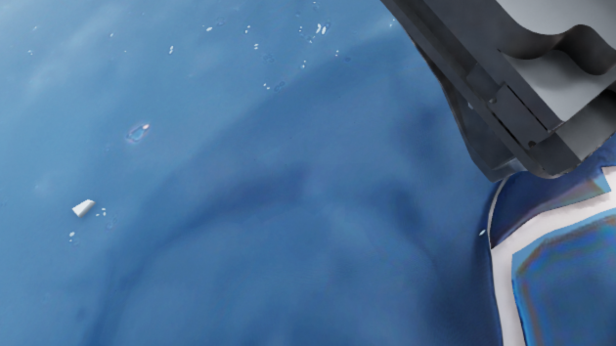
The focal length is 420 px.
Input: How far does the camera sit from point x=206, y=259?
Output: About 25.4 centimeters from the camera.
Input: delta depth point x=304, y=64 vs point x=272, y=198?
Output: Something like 4.1 centimeters.
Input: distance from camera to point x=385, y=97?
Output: About 26.3 centimeters from the camera.
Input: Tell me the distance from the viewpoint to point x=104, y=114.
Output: Roughly 33.9 centimeters from the viewpoint.
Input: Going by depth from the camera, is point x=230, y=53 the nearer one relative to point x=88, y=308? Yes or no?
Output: No.
